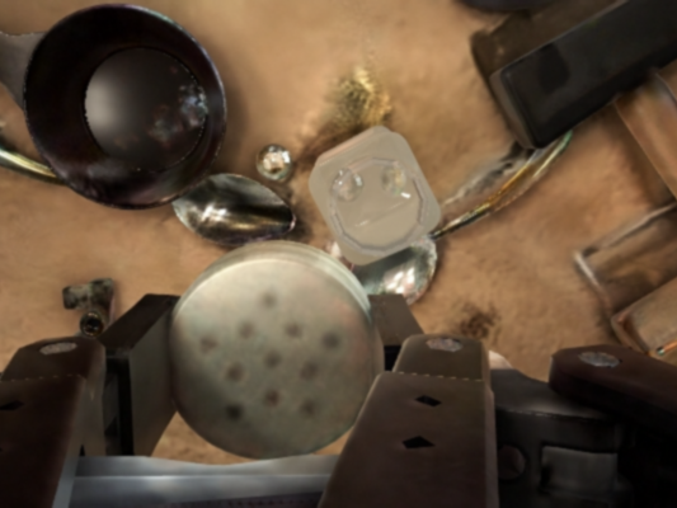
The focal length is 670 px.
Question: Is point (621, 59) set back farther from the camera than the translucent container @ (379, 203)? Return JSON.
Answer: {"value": true}

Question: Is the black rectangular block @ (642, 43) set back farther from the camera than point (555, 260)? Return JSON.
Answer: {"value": false}

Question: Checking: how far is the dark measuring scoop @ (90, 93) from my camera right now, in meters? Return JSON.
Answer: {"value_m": 0.326}

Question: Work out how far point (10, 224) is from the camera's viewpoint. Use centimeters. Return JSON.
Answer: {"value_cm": 34.4}

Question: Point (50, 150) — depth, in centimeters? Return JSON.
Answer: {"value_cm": 30.4}

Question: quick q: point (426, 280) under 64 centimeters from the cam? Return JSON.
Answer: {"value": true}

